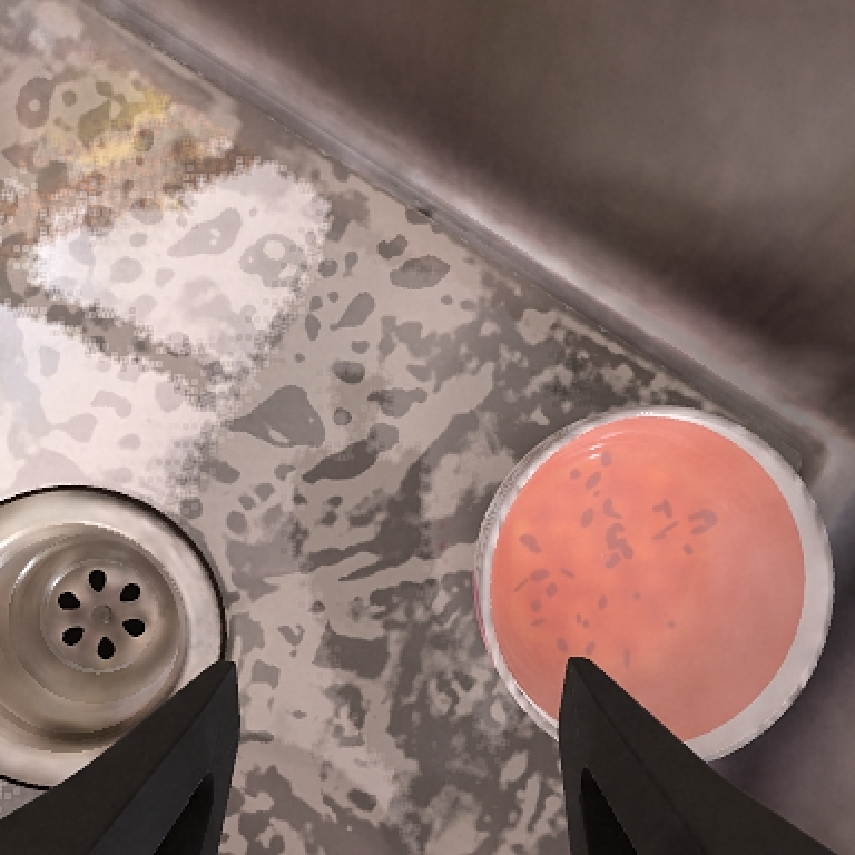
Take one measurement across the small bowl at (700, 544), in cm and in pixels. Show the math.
Physical size ≈ 12.0 cm
Opposite edges: (474, 553), (832, 602)
Size in the image = √((832 - 474)² + (602 - 553)²) = 361 px
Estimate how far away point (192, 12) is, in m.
0.270
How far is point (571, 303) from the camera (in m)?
0.296
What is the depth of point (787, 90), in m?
0.148
